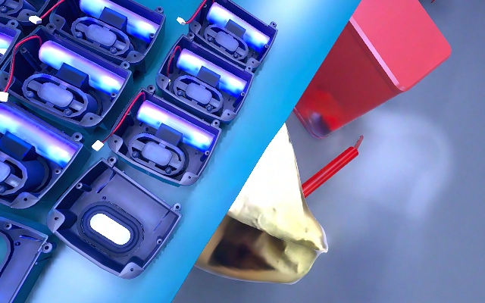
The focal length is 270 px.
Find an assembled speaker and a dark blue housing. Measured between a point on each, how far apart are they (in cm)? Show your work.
Assembled speaker: pixel (209, 79), depth: about 24.2 cm
Dark blue housing: pixel (81, 194), depth: about 21.3 cm
Gap across the image: about 13.9 cm
Depth gap = 24.2 - 21.3 = 2.9 cm
Straight-line distance = sqrt(gap across the image^2 + depth gap^2) = sqrt(13.9^2 + 2.9^2) = 14.2 cm
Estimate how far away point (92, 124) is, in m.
0.201
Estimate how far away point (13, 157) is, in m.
0.189
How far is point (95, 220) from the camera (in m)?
0.207
